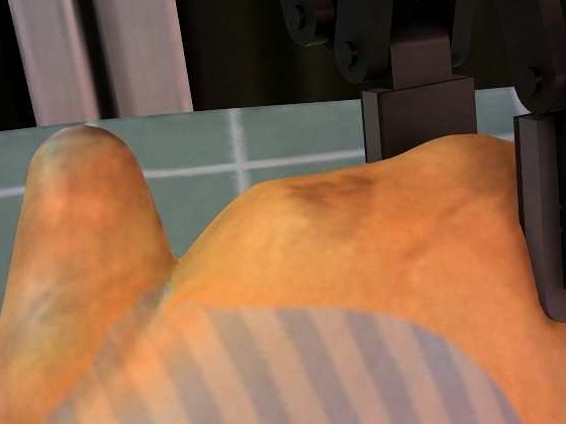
Range to the surface at (x=425, y=171)?
Options: 400 millimetres | 191 millimetres
400 millimetres

Range to the surface at (x=209, y=101)?
Options: 861 millimetres | 538 millimetres
861 millimetres

Range to the surface at (x=361, y=312)?
Options: 371 millimetres | 743 millimetres
371 millimetres

Range to the surface at (x=338, y=328)?
Options: 369 millimetres | 716 millimetres | 190 millimetres
369 millimetres

Range to the surface at (x=144, y=422)?
Options: 365 millimetres | 681 millimetres
365 millimetres

Range to the surface at (x=128, y=359)?
Options: 377 millimetres | 643 millimetres
377 millimetres

